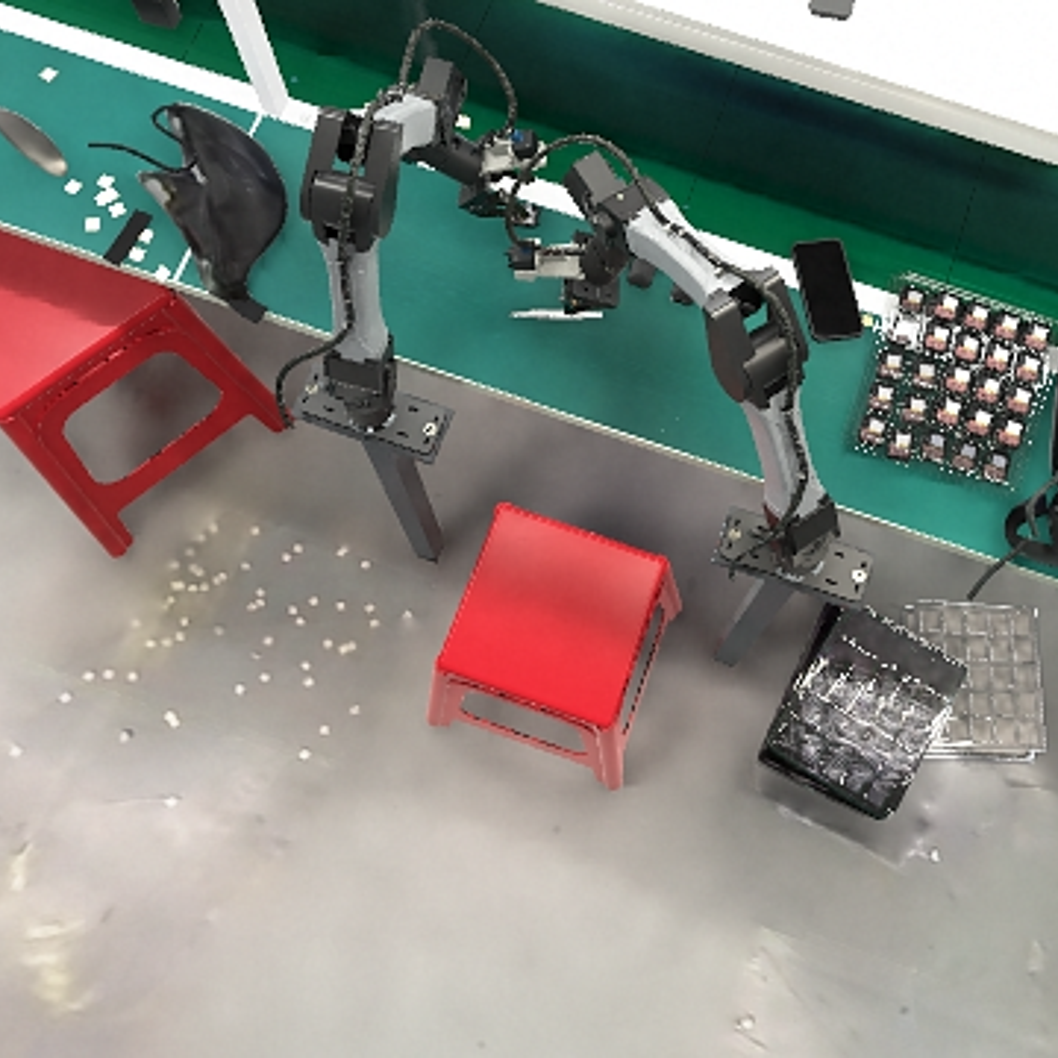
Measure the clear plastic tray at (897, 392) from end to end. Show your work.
Actual size ≈ 25.3 cm
Endpoints: (870, 355), (1042, 412)
Size in the image = √((1042 − 870)² + (412 − 355)²) = 181 px
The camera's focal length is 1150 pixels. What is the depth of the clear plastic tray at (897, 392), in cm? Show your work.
Distance = focal length × actual size ÷ size in the image = 1150 × 25.3 ÷ 181 = 160.7 cm
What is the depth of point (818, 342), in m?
1.670
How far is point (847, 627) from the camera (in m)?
2.151
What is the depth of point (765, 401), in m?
1.283
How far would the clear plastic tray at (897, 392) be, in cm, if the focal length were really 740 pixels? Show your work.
Distance = focal length × actual size ÷ size in the image = 740 × 25.3 ÷ 181 = 103.4 cm
